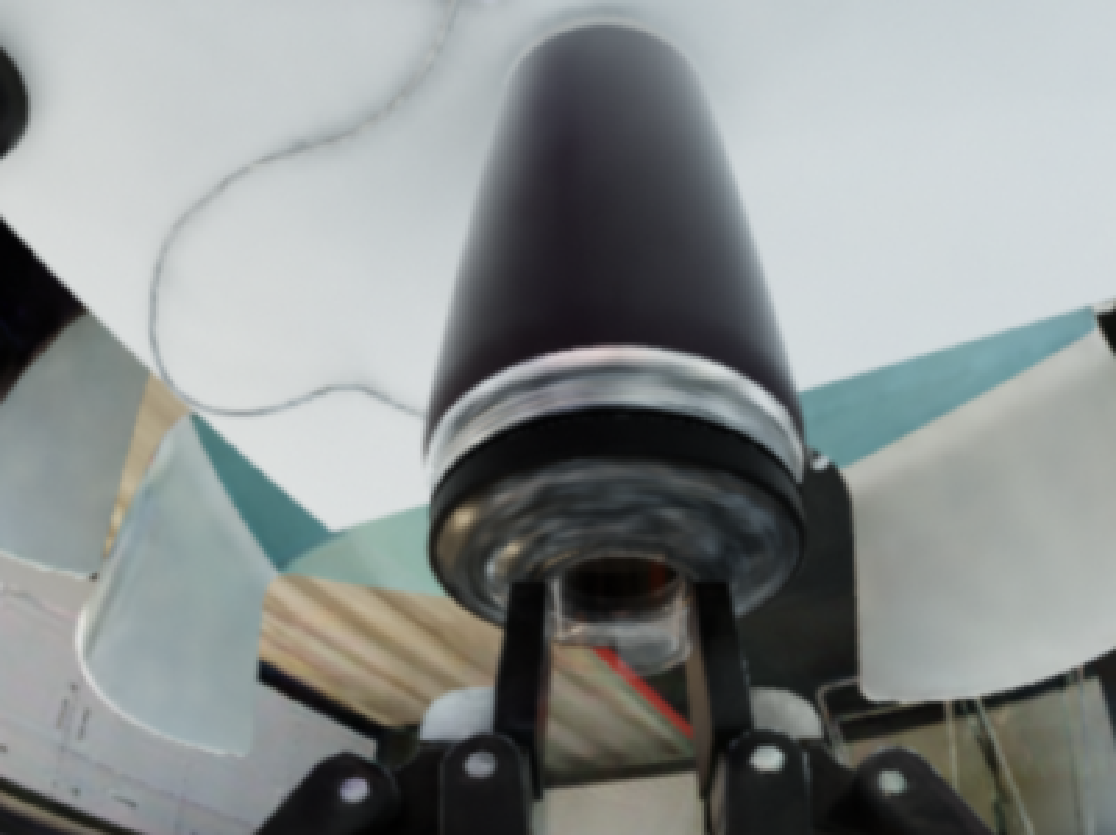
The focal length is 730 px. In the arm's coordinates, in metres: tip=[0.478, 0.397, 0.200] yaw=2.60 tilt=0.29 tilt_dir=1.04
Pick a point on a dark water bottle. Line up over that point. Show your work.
Dark water bottle: at (630, 221)
Spot straight below the gripper: (604, 138)
Gap right in the picture ~ 0.003 m
Gap up in the picture ~ 0.047 m (measured parallel to the ground, though from here the point appears below the landing spot)
Picture right, in the arm's axes = (cos(yaw), sin(yaw)) = (cos(2.60), sin(2.60)) = (-0.857, 0.516)
Picture up, in the arm's axes = (-sin(yaw), cos(yaw)) = (-0.516, -0.857)
Move = gap right * picture right + gap up * picture up = 0.003 * (-0.857, 0.516) + 0.047 * (-0.516, -0.857) = (-0.027, -0.039) m
New position = tip + move = (0.478, 0.397) + (-0.027, -0.039) = (0.451, 0.358) m
Distance to move = sqrt((-0.027)**2 + (-0.039)**2) = 0.047 m
Lined up already (within 0.02 m)? 0.047 >= 0.02, so no
